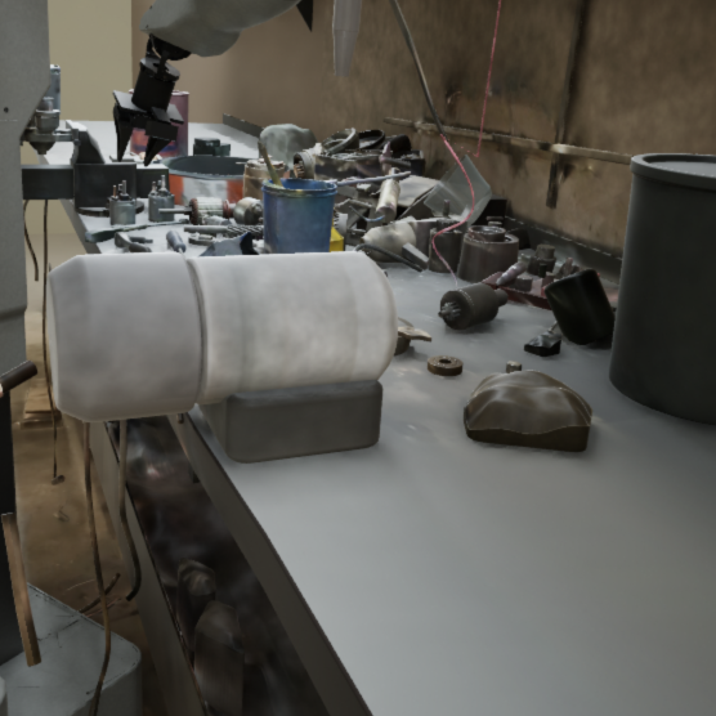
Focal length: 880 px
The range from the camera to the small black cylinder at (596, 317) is 1.137 metres.
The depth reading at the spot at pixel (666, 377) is 0.935 metres.
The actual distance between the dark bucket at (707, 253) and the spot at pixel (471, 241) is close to 0.557 metres.
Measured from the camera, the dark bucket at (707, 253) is 0.873 metres away.
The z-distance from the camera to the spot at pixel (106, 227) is 1.627 metres.
